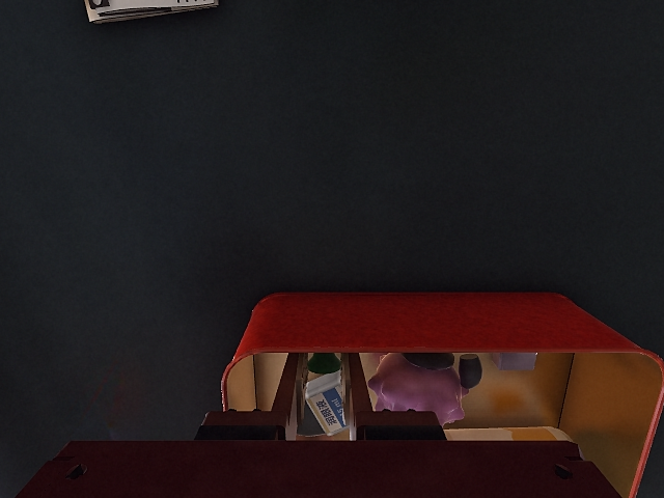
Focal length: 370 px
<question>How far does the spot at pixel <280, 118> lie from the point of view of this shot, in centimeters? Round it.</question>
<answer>The camera is 17 centimeters from the spot at pixel <280, 118>.</answer>
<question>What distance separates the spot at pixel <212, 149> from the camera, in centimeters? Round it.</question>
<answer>I'd estimate 17 centimeters.</answer>
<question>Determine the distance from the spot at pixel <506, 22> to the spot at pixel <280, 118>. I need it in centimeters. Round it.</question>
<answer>They're about 11 centimeters apart.</answer>
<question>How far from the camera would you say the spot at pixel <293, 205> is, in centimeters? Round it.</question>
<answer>About 18 centimeters from the camera.</answer>
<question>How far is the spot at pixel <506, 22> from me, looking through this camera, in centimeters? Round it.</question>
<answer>Looks like 16 centimeters.</answer>
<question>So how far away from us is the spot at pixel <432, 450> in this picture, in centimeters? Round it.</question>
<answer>The spot at pixel <432, 450> sits about 10 centimeters away.</answer>
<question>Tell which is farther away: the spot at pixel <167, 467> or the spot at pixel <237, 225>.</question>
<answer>The spot at pixel <237, 225> is further.</answer>
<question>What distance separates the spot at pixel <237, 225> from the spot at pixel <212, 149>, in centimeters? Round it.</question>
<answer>Roughly 4 centimeters.</answer>
